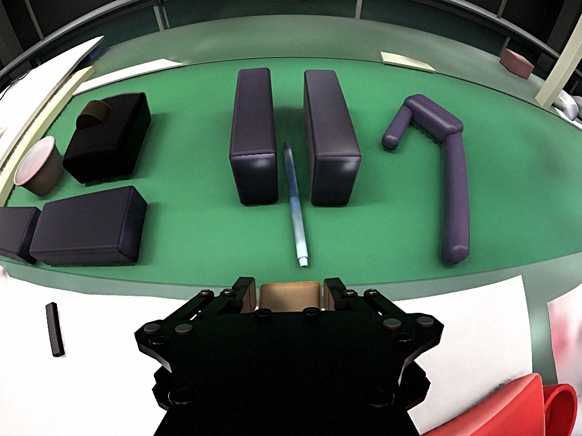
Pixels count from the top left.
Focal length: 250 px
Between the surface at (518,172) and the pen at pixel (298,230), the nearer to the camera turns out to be the pen at pixel (298,230).
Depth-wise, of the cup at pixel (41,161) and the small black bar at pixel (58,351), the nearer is the small black bar.
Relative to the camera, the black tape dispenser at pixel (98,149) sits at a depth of 0.20 m.
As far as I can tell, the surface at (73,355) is 0.14 m from the camera.
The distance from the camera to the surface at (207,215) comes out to 0.21 m.
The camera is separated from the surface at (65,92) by 0.34 m.
